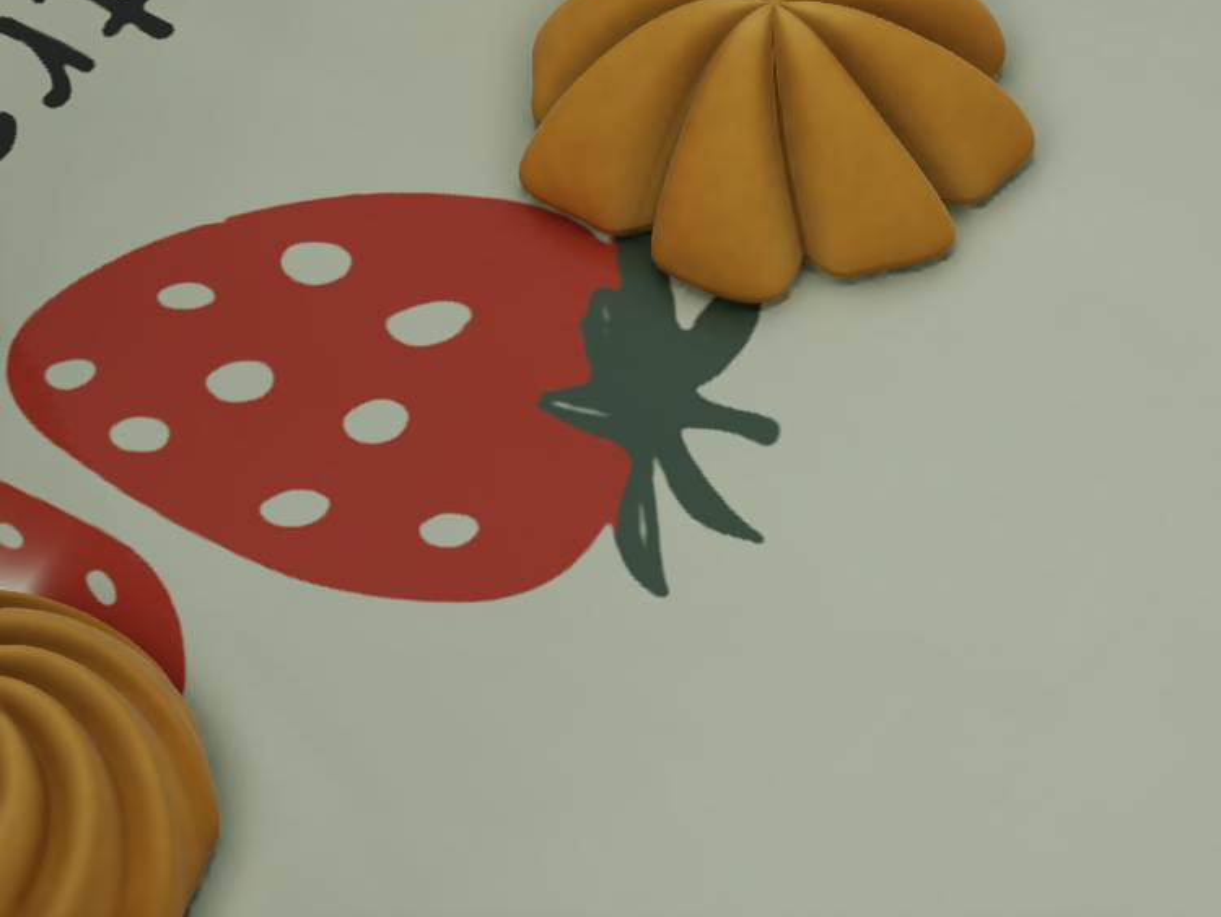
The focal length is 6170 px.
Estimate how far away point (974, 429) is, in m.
0.541
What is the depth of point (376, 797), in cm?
51.2
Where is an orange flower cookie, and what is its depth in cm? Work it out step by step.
Location: (855, 136)
Edge pixels: (530, 140), (1035, 140)
Size in the image = 1035 − 530 = 505 px
True size ≈ 4.6 cm
Distance from the camera = focal length × true size / size in the image = 6170 × 4.6 / 505 = 56.2 cm
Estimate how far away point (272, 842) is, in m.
0.508
